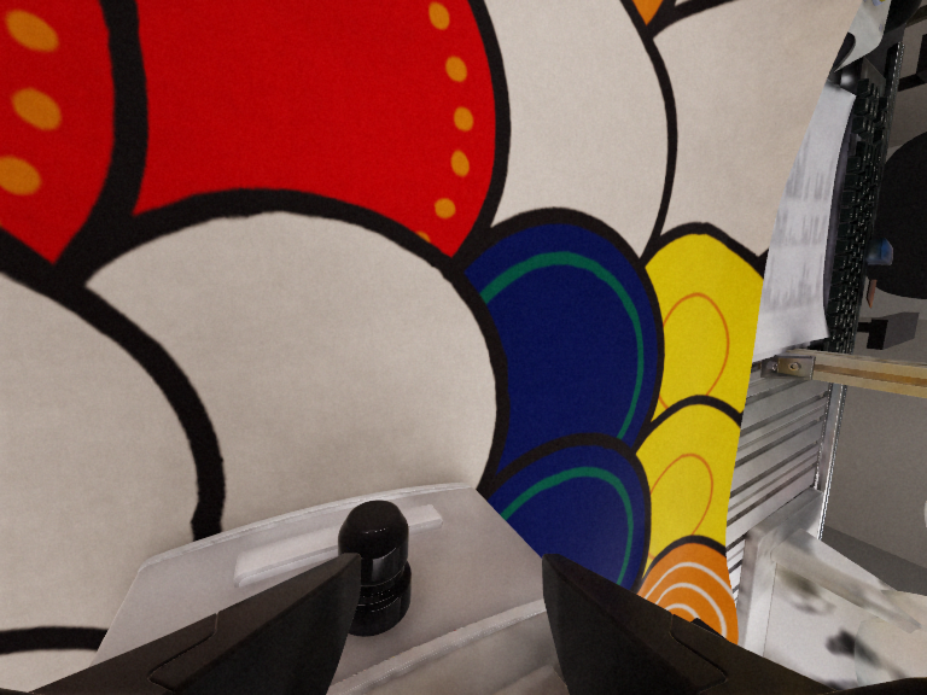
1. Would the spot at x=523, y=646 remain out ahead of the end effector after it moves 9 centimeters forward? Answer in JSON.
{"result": false}
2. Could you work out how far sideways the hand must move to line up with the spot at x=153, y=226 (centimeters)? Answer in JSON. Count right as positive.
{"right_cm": -12.2}
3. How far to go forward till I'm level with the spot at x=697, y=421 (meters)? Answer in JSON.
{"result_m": 0.269}
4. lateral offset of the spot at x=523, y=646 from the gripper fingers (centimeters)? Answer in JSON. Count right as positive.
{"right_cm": 2.3}
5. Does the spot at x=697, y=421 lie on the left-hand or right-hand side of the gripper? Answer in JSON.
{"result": "right"}
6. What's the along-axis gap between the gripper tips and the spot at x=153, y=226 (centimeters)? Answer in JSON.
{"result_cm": 4.0}
